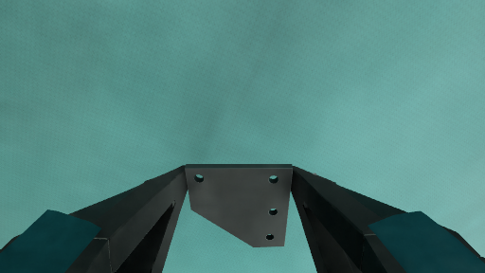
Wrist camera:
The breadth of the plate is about 2.1 inches.
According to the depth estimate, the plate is 5.2 inches from the camera.
